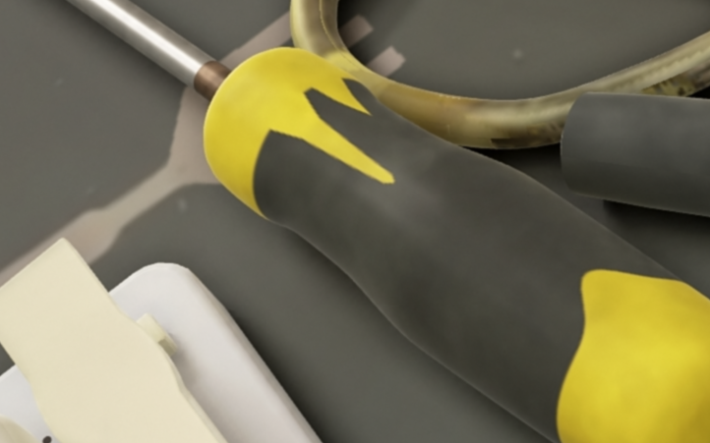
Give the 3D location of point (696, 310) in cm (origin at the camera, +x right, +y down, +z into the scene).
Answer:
(5.8, 1.5, 62.3)

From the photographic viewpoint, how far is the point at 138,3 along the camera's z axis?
74.6 centimetres

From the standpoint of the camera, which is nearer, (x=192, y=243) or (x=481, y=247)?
(x=481, y=247)

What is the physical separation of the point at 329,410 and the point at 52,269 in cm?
6.2

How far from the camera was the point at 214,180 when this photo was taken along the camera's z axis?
0.715 metres

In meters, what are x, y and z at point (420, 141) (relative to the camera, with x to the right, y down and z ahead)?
(0.012, -0.014, 0.664)

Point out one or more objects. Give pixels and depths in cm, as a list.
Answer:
- yellow grey handled screwdriver (548, 336): 62.7 cm

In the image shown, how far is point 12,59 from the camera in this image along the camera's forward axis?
0.752 metres

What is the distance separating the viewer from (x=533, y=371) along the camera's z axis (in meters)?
0.629

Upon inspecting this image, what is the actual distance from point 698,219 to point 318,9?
9.4 cm

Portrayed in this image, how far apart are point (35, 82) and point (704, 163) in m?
0.161

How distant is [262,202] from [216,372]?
0.034 metres

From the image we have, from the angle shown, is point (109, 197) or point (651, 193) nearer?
point (651, 193)

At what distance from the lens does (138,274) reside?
2.264ft

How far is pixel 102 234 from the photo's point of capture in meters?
0.719

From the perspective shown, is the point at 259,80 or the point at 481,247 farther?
the point at 259,80

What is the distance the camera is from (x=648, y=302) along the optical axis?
2.046 ft

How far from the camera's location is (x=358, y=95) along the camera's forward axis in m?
0.679
